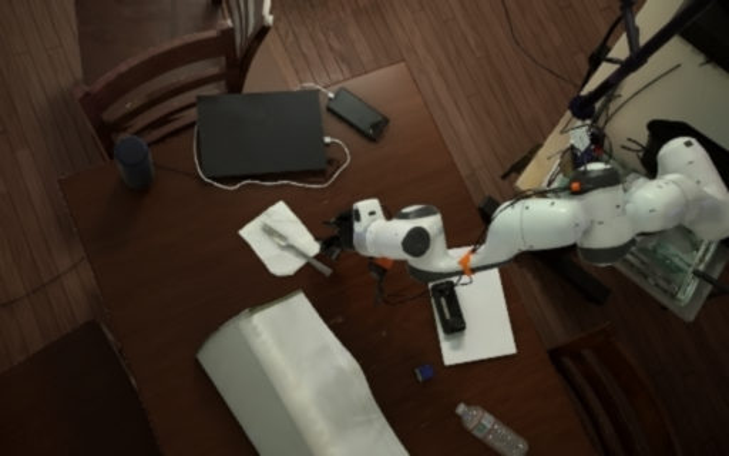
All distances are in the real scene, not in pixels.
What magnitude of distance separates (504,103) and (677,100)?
884mm

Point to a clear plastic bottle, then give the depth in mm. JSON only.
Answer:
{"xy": [479, 421], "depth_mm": 1892}

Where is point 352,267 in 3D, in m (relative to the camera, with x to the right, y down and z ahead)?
(-0.032, 0.102, 2.004)

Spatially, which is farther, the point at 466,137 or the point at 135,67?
the point at 466,137

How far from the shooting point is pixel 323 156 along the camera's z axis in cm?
204.8

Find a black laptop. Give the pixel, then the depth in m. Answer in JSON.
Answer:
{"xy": [235, 123], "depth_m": 2.024}

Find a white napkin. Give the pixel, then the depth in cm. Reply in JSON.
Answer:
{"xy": [278, 218], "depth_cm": 200.0}

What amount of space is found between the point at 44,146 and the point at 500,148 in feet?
5.557

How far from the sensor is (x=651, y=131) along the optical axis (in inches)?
80.87

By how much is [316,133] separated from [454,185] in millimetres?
406

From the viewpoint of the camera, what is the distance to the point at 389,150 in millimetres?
2110

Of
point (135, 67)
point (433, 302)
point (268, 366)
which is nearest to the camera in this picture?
point (268, 366)

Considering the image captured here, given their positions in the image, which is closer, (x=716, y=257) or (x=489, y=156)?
(x=716, y=257)

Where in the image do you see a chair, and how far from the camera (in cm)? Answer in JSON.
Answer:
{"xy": [123, 86], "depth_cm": 187.9}

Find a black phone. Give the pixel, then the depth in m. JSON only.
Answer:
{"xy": [376, 123], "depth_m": 2.108}

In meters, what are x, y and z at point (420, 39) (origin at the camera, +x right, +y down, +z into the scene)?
(0.226, -0.760, 3.091)

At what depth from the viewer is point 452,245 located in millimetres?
2069

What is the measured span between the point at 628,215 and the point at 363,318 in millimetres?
715

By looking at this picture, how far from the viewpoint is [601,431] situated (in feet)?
6.749

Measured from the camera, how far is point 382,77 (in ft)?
7.100

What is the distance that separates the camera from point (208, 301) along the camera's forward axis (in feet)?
6.283

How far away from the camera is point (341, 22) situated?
3.047 meters
